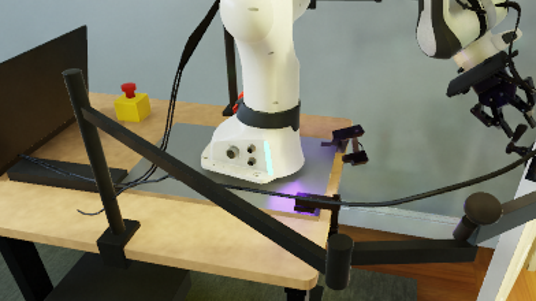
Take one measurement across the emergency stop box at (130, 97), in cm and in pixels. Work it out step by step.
Real size ≈ 10.4 cm
Edge pixels: (127, 82), (135, 121)
Apparent size = √((135 − 127)² + (121 − 82)²) = 40 px
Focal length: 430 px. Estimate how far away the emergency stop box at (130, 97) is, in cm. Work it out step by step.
Depth = focal length × real size / apparent size = 430 × 10.4 / 40 = 111.8 cm
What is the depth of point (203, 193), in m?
0.488
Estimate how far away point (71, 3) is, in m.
1.816
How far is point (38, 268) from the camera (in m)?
1.434
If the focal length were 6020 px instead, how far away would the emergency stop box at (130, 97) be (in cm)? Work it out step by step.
Depth = focal length × real size / apparent size = 6020 × 10.4 / 40 = 1565.2 cm
